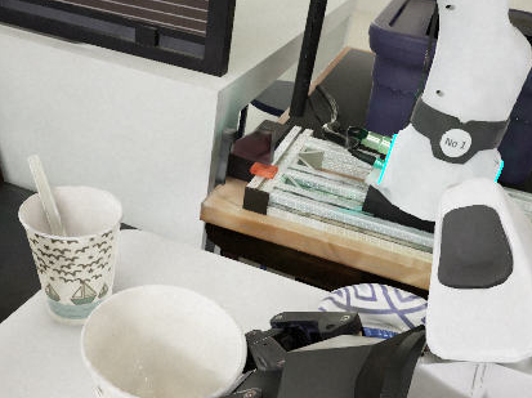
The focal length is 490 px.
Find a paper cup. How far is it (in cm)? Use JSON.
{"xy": [92, 251], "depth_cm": 42.5}
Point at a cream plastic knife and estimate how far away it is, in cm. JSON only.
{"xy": [54, 220], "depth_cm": 46.6}
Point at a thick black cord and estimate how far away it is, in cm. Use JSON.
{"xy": [358, 134], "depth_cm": 78.4}
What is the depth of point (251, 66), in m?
0.996
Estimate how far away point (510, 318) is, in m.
0.141
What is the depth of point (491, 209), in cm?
16.1
